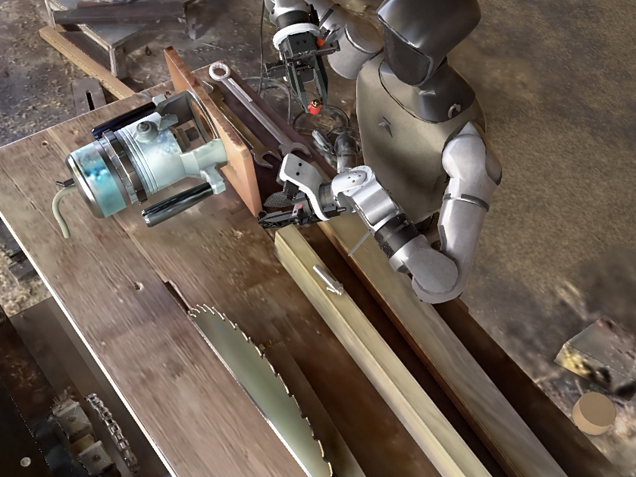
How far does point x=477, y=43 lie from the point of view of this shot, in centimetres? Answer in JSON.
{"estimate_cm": 308}
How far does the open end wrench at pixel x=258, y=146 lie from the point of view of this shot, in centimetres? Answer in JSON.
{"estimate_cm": 146}
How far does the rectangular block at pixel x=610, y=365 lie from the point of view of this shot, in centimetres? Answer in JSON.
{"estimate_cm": 215}
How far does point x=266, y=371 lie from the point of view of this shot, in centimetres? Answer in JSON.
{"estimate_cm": 106}
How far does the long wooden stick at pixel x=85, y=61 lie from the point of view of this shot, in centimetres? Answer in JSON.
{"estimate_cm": 275}
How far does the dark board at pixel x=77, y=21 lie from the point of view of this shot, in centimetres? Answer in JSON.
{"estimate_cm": 264}
